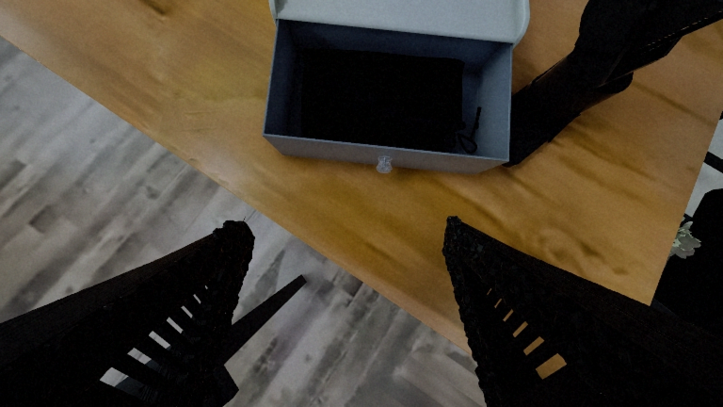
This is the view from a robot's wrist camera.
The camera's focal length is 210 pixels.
depth order the surface at [612, 254] vs the surface at [479, 374] - farther:
The surface at [612, 254].
range the surface at [605, 140] to the surface at [574, 198]:
9.5 cm.
lens-to-surface at [525, 63] distance:
29.1 cm.
direct distance the surface at [612, 254]–the surface at [479, 374]:
31.5 cm.
depth of the surface at [19, 34]:
26.3 cm.
distance camera to the surface at [342, 225]:
24.5 cm.
lens-to-surface at [574, 198] distance:
26.4 cm.
